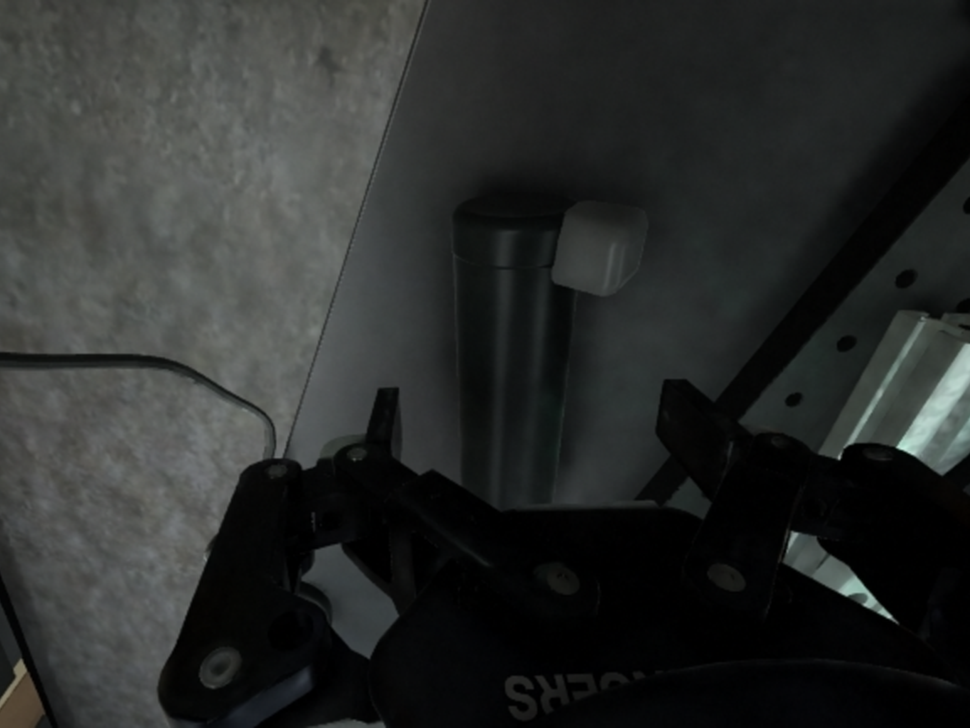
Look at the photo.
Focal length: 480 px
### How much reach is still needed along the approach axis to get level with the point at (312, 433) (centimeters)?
3.2 cm.

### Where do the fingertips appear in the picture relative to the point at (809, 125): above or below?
Below.

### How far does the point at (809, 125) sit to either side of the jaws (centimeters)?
Right: 8.5 cm.

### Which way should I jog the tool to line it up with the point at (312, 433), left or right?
Left.

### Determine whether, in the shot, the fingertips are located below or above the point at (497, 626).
Above.

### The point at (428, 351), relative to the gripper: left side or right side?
Left.

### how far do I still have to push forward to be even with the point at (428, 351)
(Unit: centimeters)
2.5 cm.

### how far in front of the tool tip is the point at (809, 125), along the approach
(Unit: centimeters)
1.0 cm.

